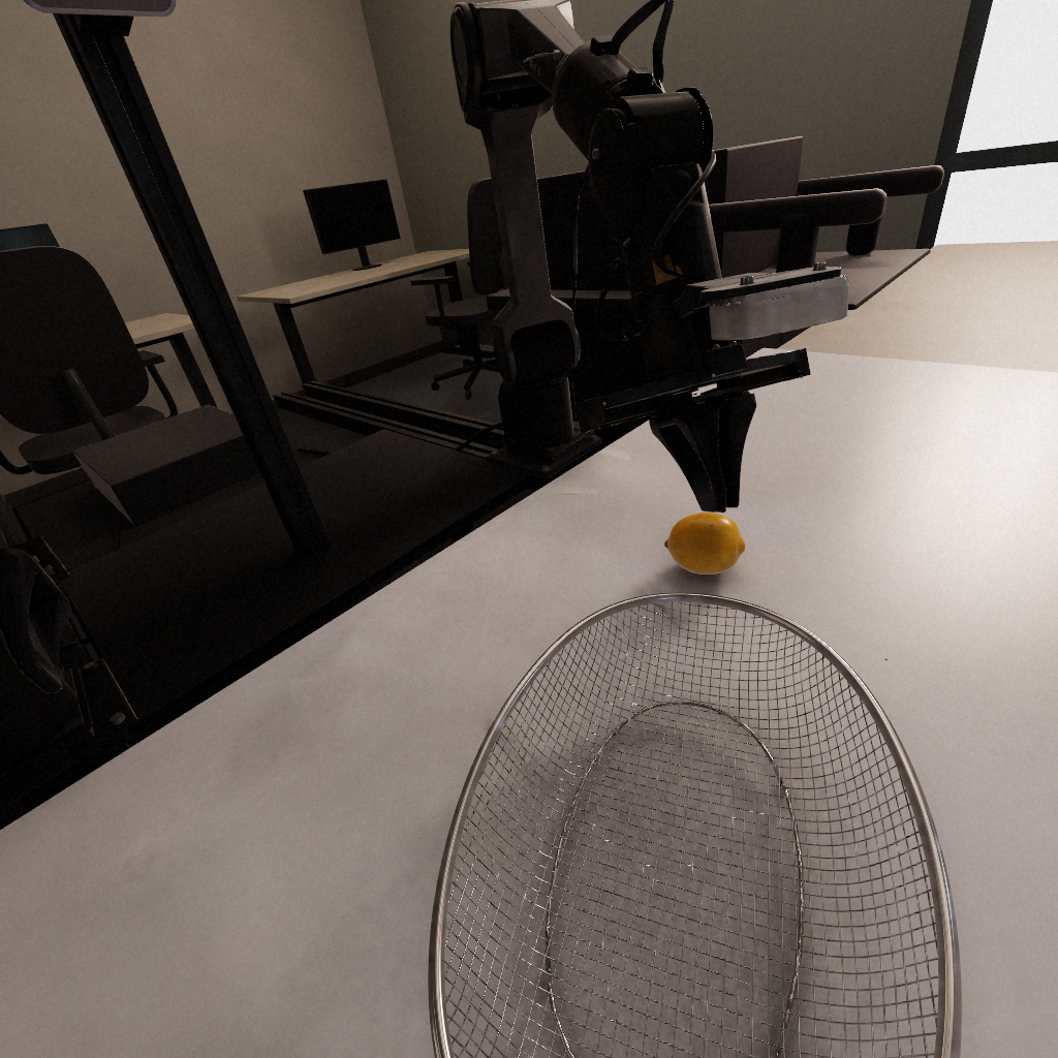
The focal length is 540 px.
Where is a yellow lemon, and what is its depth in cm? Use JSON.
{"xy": [696, 552], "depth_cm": 47.6}
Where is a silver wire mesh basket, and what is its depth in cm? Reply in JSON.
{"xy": [944, 943], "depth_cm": 20.4}
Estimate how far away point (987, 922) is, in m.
0.263
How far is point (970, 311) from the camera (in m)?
1.097
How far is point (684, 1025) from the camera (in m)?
0.247
